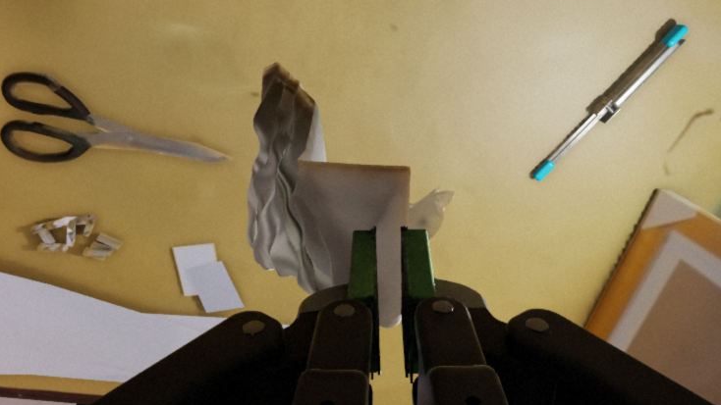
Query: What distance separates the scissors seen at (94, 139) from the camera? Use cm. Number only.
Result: 42.2
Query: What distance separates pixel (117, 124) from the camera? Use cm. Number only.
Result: 42.1
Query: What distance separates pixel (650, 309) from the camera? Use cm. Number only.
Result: 49.0
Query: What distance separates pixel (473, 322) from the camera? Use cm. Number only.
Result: 11.0
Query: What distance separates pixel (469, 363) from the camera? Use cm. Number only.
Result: 9.2
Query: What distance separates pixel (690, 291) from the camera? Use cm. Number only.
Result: 45.4
